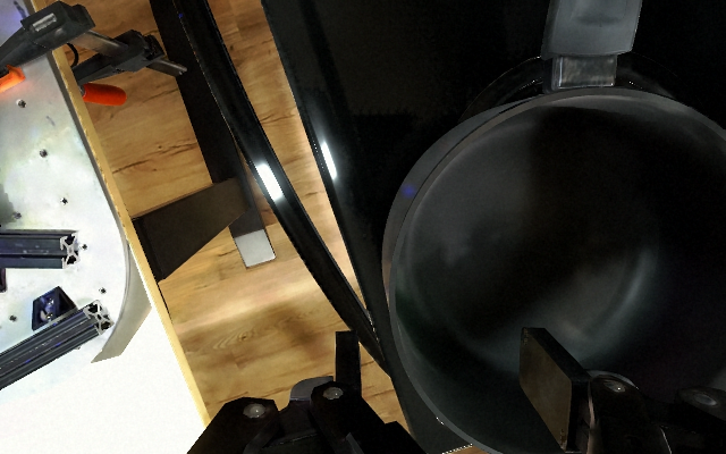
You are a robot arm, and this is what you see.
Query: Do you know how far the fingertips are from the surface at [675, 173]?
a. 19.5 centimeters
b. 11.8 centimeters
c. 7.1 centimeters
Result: a
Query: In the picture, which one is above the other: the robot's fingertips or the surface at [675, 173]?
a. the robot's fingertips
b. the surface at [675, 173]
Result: b
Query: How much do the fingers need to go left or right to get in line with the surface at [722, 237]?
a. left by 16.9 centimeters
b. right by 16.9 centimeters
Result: b
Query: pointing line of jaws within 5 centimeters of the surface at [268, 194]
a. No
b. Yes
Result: a
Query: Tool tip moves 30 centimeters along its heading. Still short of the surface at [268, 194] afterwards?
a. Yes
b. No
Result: b
